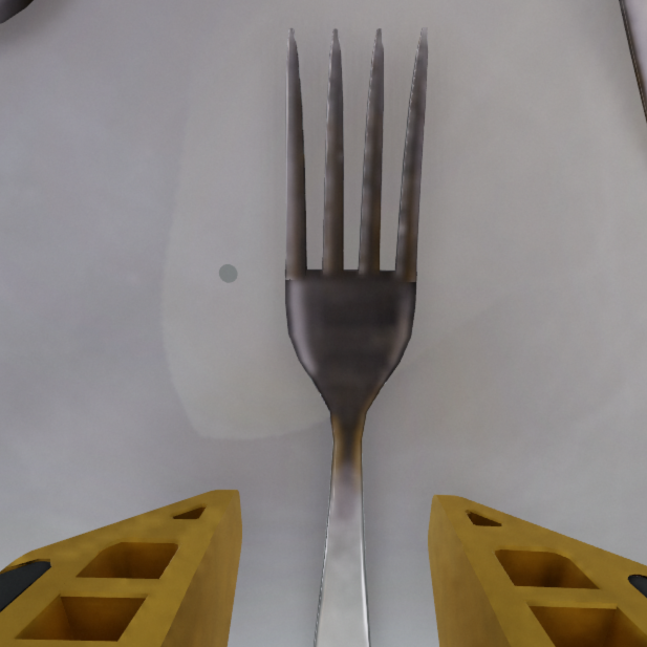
<question>Work out how far the surface at (58, 131) is from the camera's viewpoint. I need it in metres. No need to be exact.</question>
<answer>0.09</answer>
<question>How much distance separates the camera from the surface at (55, 425)? I need it in metres. No need to be exact.</question>
<answer>0.11</answer>
<question>Depth to the surface at (422, 341), please. I need it in metres. No need to be exact.</question>
<answer>0.10</answer>
<question>camera to the surface at (423, 285) distance pls
I need it in metres. No need to be exact.</question>
<answer>0.09</answer>
<question>How far from the surface at (58, 131) is the surface at (423, 285)? I need it in metres. No need to be exact.</question>
<answer>0.08</answer>
<question>Need depth of the surface at (179, 369) from the camera. I need it in metres. No need to be exact.</question>
<answer>0.10</answer>
